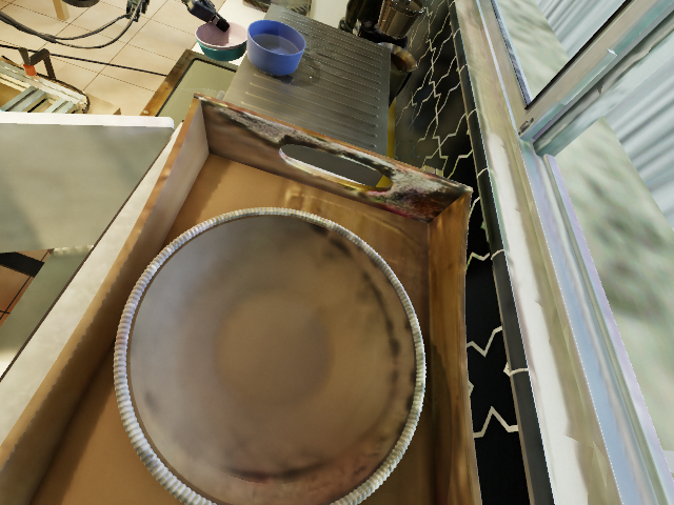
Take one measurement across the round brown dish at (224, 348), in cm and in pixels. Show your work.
Real span: about 24.5 cm
Opposite edges: (114, 366), (425, 366)
Span in the image = 425 - 114 = 311 px
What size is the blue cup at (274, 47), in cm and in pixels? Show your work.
Real span: about 9.9 cm
Opposite edges: (247, 38), (301, 56)
Span in the image = sqrt((301 - 247)^2 + (56 - 38)^2) = 57 px
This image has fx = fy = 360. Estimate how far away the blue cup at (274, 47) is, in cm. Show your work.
Depth = focal length * real span / span in the image = 360 * 9.9 / 57 = 62.5 cm
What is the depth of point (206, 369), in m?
0.304
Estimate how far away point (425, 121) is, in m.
0.888
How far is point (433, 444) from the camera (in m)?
0.336
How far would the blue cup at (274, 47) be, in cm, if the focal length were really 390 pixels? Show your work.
Depth = focal length * real span / span in the image = 390 * 9.9 / 57 = 67.7 cm
